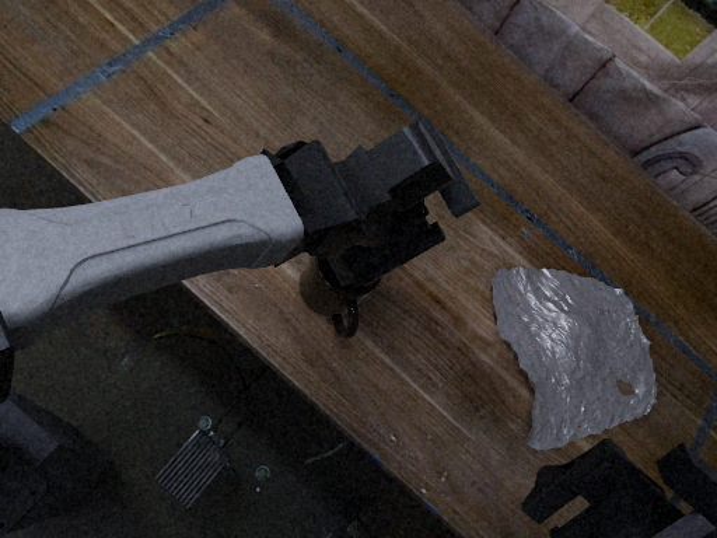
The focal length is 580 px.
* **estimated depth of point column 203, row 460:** 1139 mm
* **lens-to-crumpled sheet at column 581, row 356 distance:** 892 mm
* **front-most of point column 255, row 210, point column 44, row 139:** Point column 255, row 210
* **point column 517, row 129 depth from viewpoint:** 1022 mm
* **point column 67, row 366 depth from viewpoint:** 1449 mm
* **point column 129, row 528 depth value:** 1376 mm
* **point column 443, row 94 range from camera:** 997 mm
